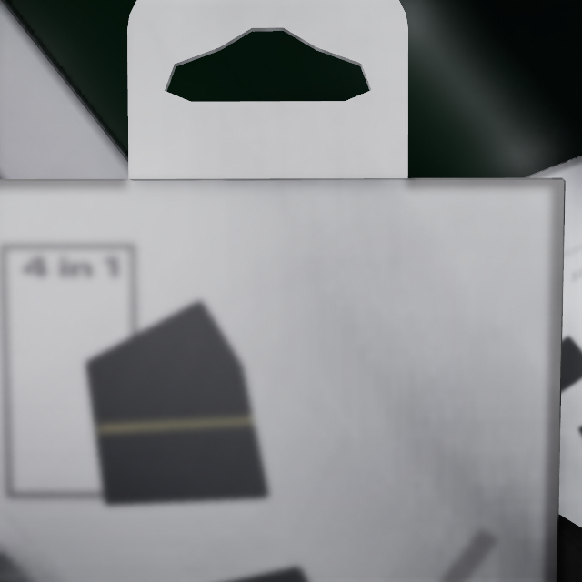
Query: Please tell me the depth of the spot at (x=400, y=60) as seen from the camera. Report lengths in m.
Result: about 0.084m
Query: Please tell me the depth of the spot at (x=218, y=46) as seen from the camera. Report lengths in m.
Result: about 0.084m
Query: Please tell me the depth of the spot at (x=283, y=230) as seen from the camera. Report lengths in m.
Result: about 0.086m
Query: Please tell me the depth of the spot at (x=283, y=431) as seen from the camera. Report lengths in m.
Result: about 0.087m
Query: Please tell me the depth of the spot at (x=323, y=182) as seen from the camera. Report lengths in m.
Result: about 0.085m
Query: Please tell me the depth of the spot at (x=366, y=259) as seen from the camera. Report lengths in m.
Result: about 0.086m
